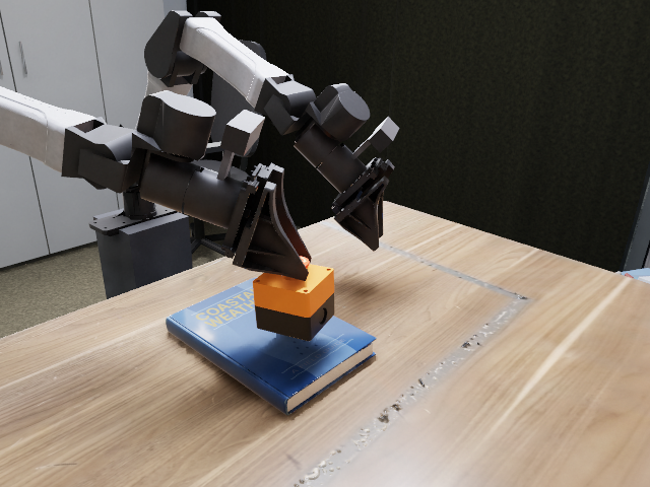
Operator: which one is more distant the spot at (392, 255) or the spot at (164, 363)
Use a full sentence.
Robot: Depth comparison of the spot at (392, 255) and the spot at (164, 363): the farther is the spot at (392, 255).
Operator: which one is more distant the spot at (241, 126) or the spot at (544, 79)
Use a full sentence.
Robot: Depth comparison of the spot at (241, 126) and the spot at (544, 79): the farther is the spot at (544, 79).
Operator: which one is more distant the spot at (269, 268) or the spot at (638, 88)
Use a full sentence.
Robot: Depth comparison of the spot at (269, 268) and the spot at (638, 88): the farther is the spot at (638, 88).
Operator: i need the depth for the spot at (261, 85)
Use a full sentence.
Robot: The spot at (261, 85) lies at roughly 79.6 cm from the camera.
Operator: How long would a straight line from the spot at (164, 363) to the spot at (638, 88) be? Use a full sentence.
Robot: Taking depth into account, the spot at (164, 363) and the spot at (638, 88) are 188.5 cm apart.
